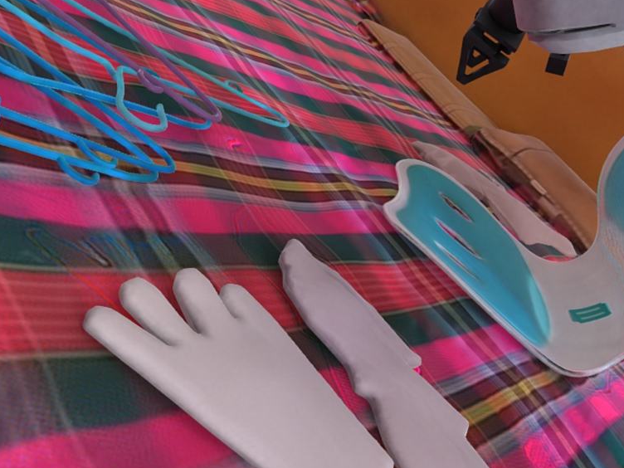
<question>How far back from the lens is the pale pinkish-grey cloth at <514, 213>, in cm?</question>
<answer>Estimated at 109 centimetres.</answer>
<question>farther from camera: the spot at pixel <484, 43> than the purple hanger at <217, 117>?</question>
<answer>yes</answer>
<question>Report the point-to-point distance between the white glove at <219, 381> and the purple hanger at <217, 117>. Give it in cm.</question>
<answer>Approximately 29 centimetres.</answer>
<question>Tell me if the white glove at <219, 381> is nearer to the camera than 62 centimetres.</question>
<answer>yes</answer>
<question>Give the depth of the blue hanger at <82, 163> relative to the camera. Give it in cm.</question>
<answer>Roughly 43 centimetres from the viewpoint.</answer>
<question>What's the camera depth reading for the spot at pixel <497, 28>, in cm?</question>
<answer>Around 83 centimetres.</answer>
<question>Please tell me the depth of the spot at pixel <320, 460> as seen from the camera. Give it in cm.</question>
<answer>Its depth is about 35 centimetres.</answer>
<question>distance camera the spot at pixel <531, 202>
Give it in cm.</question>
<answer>I'd estimate 127 centimetres.</answer>
